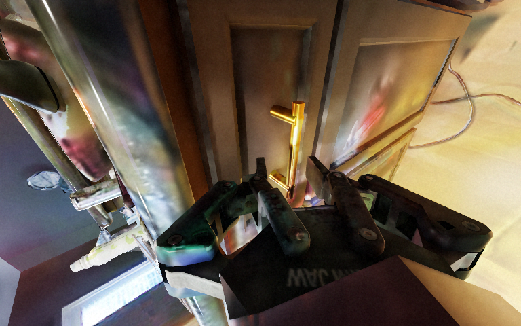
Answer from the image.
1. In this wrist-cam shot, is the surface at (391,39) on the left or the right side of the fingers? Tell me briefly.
Confirmed: right.
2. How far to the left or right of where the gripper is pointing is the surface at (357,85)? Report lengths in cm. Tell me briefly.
Roughly 12.3 cm to the right for the surface at (357,85).
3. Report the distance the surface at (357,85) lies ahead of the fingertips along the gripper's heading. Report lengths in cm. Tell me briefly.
12.5 cm or so.
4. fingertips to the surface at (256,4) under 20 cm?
yes
